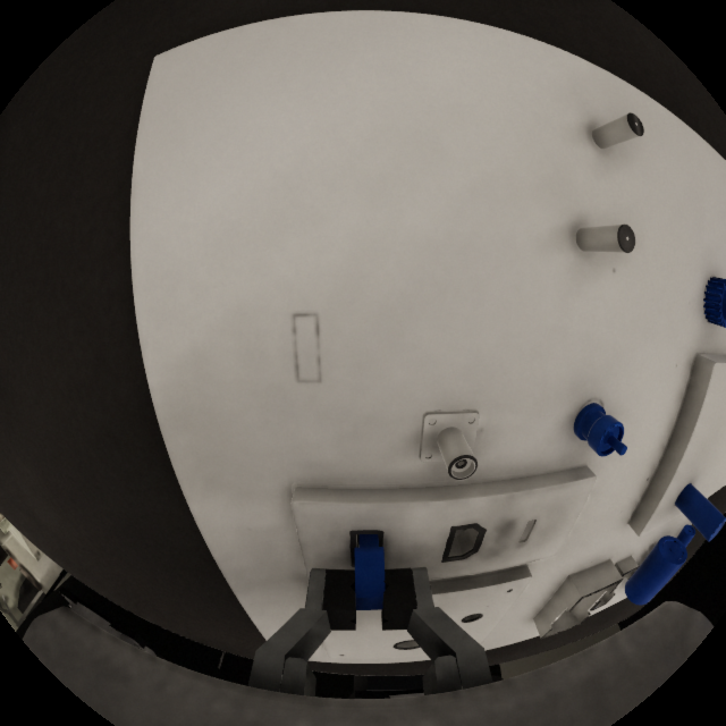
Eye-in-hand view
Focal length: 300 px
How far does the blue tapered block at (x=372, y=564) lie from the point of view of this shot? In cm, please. about 8.1 cm
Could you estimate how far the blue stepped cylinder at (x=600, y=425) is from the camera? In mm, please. about 77 mm
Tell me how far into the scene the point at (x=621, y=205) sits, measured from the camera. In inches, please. about 2.6 in
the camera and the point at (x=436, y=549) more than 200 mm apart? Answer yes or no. no
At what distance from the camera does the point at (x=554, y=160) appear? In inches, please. about 2.5 in
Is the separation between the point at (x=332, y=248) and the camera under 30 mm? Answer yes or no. no
